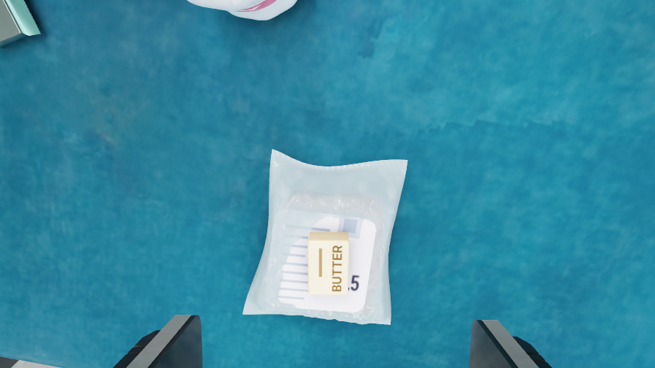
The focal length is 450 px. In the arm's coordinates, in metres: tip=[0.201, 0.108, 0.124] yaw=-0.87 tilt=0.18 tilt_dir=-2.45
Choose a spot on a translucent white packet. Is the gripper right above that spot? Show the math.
Translucent white packet: pixel (365, 209)
Where the gripper would land: (338, 198)
Offset right in the image ≈ 0.017 m
Offset up in the image ≈ -0.006 m
Image right, in the arm's axes = (cos(yaw), sin(yaw)) = (cos(-0.87), sin(-0.87)) = (0.645, -0.764)
Image up, in the arm's axes = (-sin(yaw), cos(yaw)) = (0.764, 0.645)
Move = offset right × image right + offset up × image up = 0.017 × (0.645, -0.764) + (-0.006) × (0.764, 0.645) = (0.006, -0.017) m
New position = tip + move = (0.201, 0.108) + (0.006, -0.017) = (0.207, 0.091) m
Length of the move = √(0.006² + (-0.017)²) = 0.018 m
Lined up (within 0.02 m)? 0.018 < 0.02, so yes
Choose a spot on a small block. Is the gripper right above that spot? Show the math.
Small block: pixel (334, 269)
Where the gripper would land: (338, 198)
Offset right in the image ≈ -0.002 m
Offset up in the image ≈ -0.043 m
Image right, in the arm's axes = (cos(yaw), sin(yaw)) = (cos(-0.87), sin(-0.87)) = (0.645, -0.764)
Image up, in the arm's axes = (-sin(yaw), cos(yaw)) = (0.764, 0.645)
Move = offset right × image right + offset up × image up = -0.002 × (0.645, -0.764) + (-0.043) × (0.764, 0.645) = (-0.034, -0.026) m
New position = tip + move = (0.201, 0.108) + (-0.034, -0.026) = (0.167, 0.082) m
Length of the move = √((-0.034)² + (-0.026)²) = 0.043 m
Lined up (within 0.02 m)? 0.043 ≥ 0.02, so no
